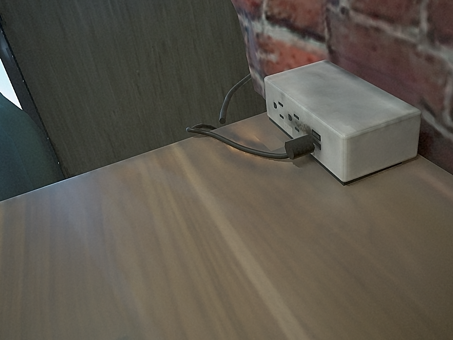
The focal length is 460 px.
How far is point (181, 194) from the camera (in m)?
0.40
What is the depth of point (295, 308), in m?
0.28
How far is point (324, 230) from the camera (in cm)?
33.2
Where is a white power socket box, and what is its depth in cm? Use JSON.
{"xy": [381, 123], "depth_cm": 35.1}
